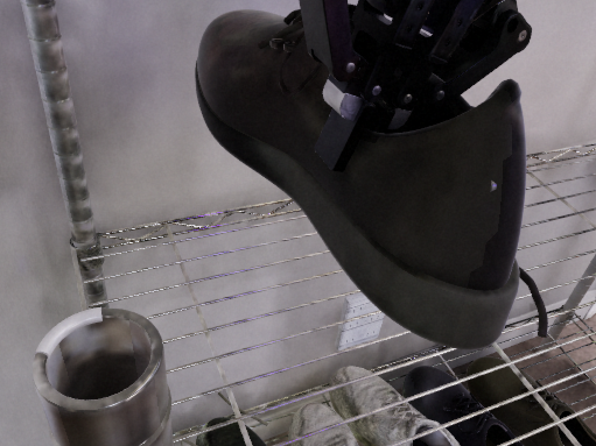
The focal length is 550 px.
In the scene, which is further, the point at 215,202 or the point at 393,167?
the point at 215,202

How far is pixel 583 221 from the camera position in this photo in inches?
41.15

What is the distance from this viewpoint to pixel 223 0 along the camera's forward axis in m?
0.494

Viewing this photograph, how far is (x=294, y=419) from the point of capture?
85.9 cm

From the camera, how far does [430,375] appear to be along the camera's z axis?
919 millimetres

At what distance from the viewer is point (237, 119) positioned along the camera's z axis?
349 mm

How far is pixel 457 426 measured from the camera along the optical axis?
836 millimetres

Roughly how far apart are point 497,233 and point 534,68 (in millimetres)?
602

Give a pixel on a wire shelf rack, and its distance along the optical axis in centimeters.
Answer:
(120, 422), 9.7 centimeters

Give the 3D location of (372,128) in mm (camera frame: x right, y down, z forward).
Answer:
(35, -44, 257)

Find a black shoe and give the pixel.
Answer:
[418,212]

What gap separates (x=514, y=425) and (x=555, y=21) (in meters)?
0.619

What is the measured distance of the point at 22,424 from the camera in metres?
0.732

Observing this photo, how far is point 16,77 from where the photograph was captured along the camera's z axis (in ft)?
1.515

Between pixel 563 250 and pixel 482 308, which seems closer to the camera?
pixel 482 308

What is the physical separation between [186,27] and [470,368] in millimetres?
759

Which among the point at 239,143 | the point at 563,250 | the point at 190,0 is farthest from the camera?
the point at 563,250

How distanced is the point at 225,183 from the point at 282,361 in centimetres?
39.3

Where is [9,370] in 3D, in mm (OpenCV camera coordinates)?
(-341, 175, 663)
